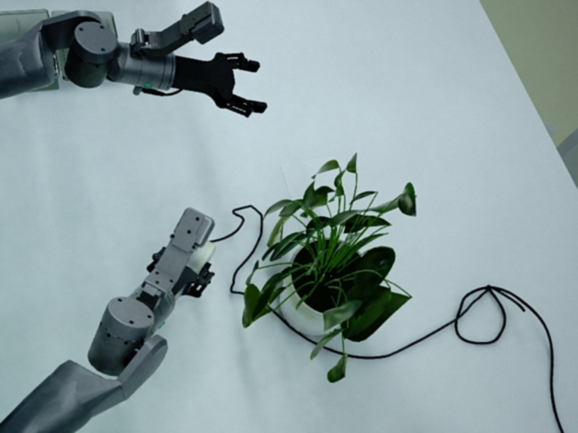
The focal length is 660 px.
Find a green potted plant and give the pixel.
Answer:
(312, 294)

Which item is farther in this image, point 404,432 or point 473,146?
point 473,146

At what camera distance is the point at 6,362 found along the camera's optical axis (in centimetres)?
99.2

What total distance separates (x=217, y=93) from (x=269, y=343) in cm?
41.3

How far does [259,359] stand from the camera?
107.5 centimetres

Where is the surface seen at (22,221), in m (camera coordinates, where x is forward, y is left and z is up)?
(1.099, 0.443, -0.008)

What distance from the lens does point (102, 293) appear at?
1071 mm

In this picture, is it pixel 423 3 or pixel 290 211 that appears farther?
pixel 423 3

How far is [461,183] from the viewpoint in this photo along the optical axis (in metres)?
1.328

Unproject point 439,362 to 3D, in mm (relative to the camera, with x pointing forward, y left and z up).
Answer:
(1139, -260, -252)

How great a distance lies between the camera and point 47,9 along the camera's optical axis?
131.1cm

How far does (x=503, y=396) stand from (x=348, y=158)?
51.9 cm

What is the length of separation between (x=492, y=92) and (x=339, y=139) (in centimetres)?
39.7

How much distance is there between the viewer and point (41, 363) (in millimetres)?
1002

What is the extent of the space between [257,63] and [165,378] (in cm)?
51.6

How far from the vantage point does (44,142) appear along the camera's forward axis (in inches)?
46.25

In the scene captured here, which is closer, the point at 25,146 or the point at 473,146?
the point at 25,146

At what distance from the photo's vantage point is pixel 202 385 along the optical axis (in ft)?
3.403
